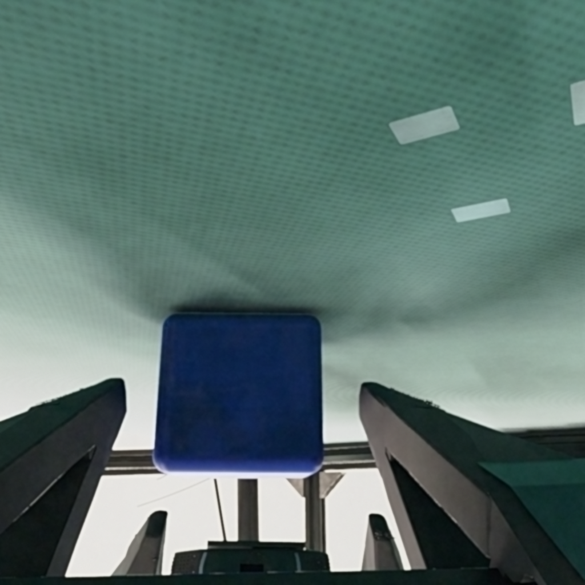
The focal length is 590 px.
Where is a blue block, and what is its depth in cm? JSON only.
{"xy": [267, 376], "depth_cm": 14.2}
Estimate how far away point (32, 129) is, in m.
0.076
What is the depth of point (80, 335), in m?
0.174
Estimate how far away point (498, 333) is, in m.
0.174
